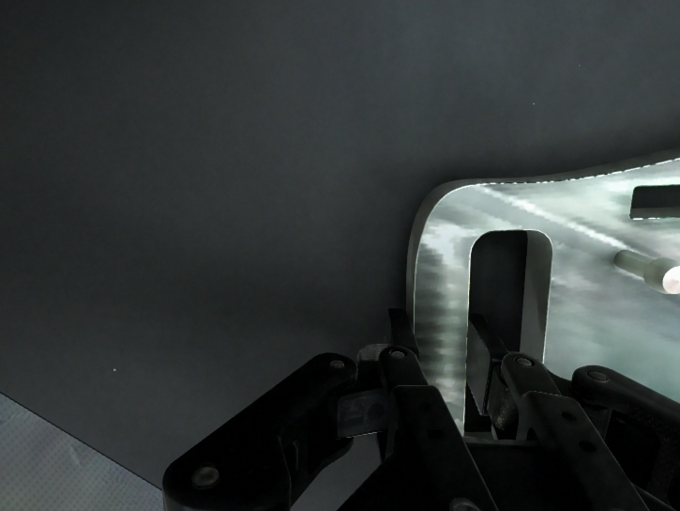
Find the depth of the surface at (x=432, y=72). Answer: 15.2cm
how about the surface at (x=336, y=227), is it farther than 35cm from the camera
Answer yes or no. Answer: no
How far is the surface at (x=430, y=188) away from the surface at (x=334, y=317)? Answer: 6.9cm
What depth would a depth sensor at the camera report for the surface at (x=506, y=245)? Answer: 16.7cm
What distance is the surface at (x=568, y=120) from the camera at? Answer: 15.3cm
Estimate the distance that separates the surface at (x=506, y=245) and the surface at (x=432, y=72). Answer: 7.4cm
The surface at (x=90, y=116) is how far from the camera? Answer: 16.3cm
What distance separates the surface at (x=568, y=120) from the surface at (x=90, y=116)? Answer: 18.7cm
